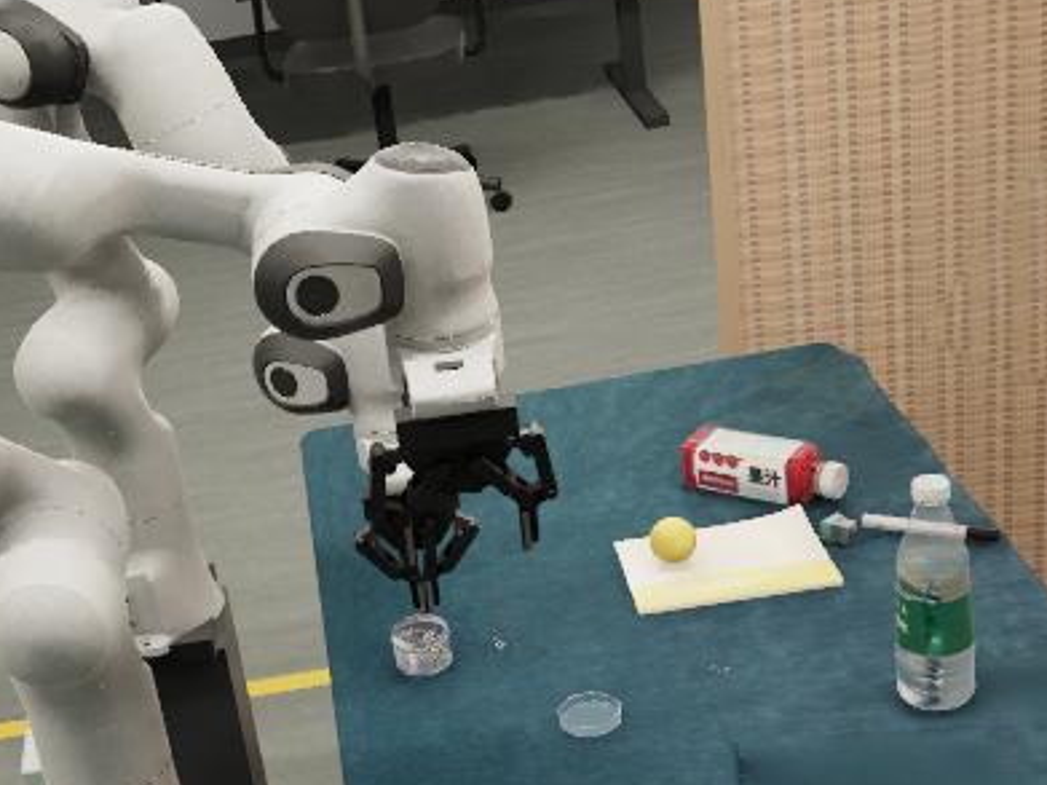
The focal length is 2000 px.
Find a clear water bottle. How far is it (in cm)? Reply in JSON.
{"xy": [930, 630], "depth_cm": 178.7}
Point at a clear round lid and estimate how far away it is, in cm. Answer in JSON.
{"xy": [593, 722], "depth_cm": 190.8}
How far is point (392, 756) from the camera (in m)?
1.92
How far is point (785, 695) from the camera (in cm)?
189.4
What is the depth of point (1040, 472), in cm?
271.3
